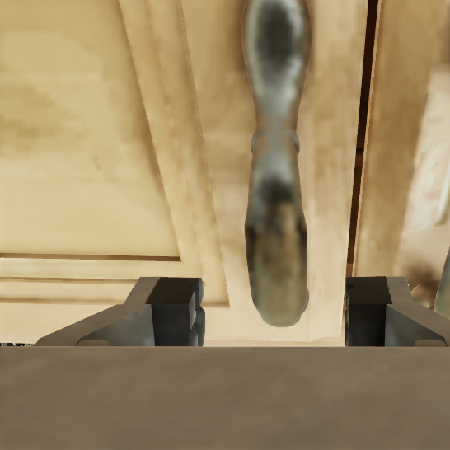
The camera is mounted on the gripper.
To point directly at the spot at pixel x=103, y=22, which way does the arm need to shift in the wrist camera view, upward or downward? Up.
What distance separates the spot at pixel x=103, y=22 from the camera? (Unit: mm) Approx. 150 mm.
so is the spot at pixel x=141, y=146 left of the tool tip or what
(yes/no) Yes.
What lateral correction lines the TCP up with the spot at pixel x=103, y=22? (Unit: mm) 40 mm to the left.
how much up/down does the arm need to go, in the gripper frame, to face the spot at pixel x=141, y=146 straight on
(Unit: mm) 32 mm up.
